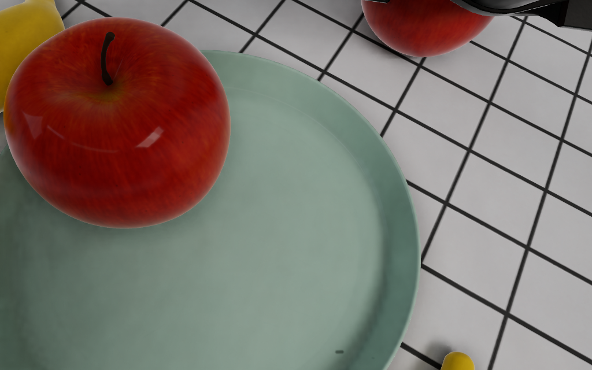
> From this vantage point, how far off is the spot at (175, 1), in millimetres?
279
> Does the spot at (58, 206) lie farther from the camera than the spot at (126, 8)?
nope
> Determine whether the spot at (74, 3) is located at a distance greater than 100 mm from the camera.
yep
